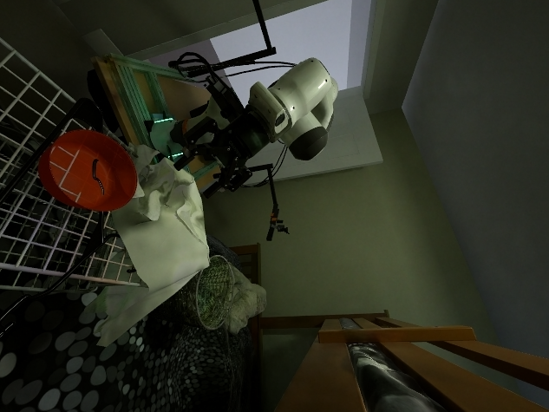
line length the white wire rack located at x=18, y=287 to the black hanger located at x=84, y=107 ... 0.342 m
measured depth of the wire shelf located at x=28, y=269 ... 0.258 m
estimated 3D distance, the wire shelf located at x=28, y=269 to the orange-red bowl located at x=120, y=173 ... 0.177 m
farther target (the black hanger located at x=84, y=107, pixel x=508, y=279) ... pixel x=508, y=279
